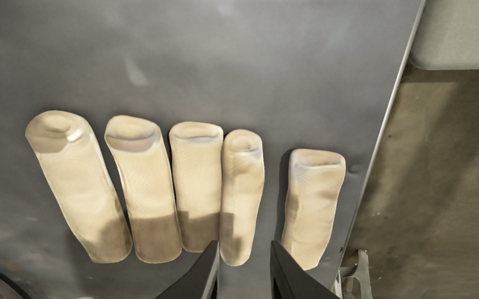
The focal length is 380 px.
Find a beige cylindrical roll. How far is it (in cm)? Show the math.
Position in the image: (317, 209)
Endpoints: (285, 207), (335, 212)
Apparent size = √((335 − 285)² + (212 − 207)²) = 50 px
Actual size ≈ 3.0 cm
Distance from the camera = focal length × actual size ÷ apparent size = 380 × 3.0 ÷ 50 = 22.8 cm
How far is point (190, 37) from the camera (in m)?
0.168
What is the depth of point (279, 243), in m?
0.150
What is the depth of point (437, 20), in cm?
59.9
